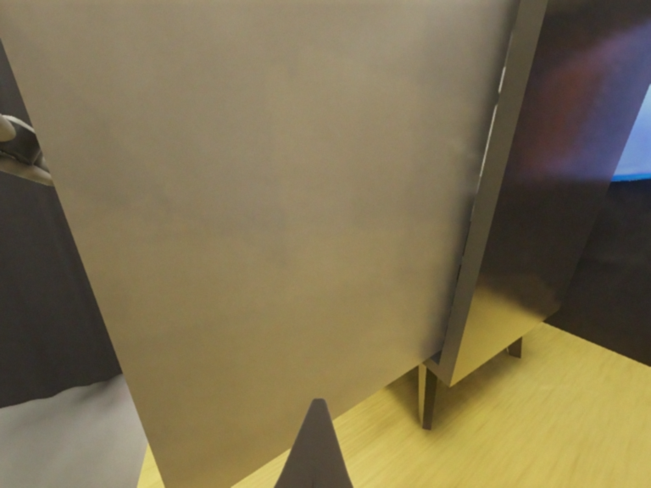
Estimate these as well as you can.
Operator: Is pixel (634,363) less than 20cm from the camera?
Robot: no
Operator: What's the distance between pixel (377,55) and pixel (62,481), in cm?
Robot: 151.8cm
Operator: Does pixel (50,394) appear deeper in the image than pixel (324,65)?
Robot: yes
